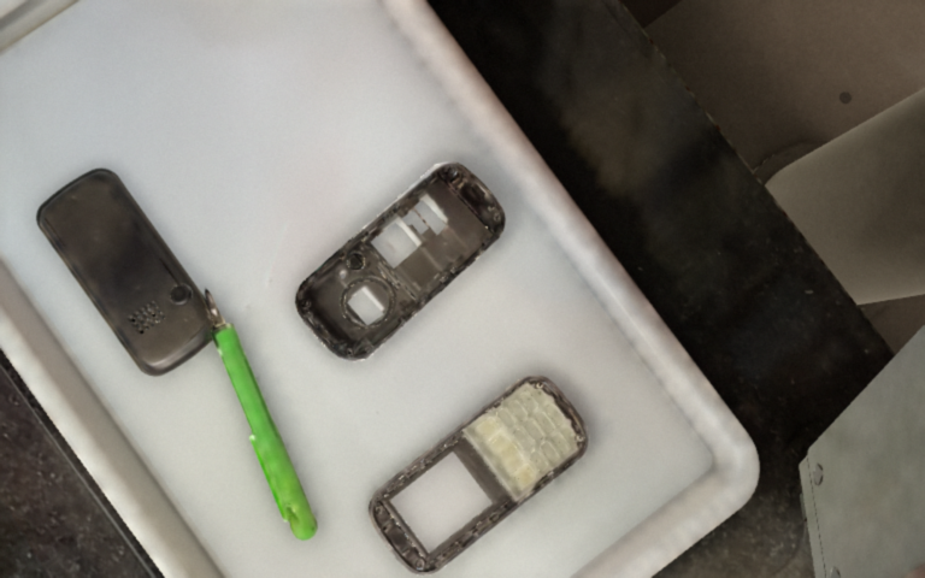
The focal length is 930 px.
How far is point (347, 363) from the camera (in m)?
0.425
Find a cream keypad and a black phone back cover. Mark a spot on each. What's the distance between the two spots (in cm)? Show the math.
Cream keypad: pixel (534, 430), depth ≈ 42.1 cm
Black phone back cover: pixel (136, 264), depth ≈ 41.8 cm
Offset in the image plane ≈ 19.5 cm
Depth offset = 42.1 - 41.8 = 0.3 cm
Distance = √(offset in the image plane² + depth offset²) = √(19.5² + 0.3²) = 19.5 cm
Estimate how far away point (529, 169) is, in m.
0.421
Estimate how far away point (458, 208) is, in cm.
43.1
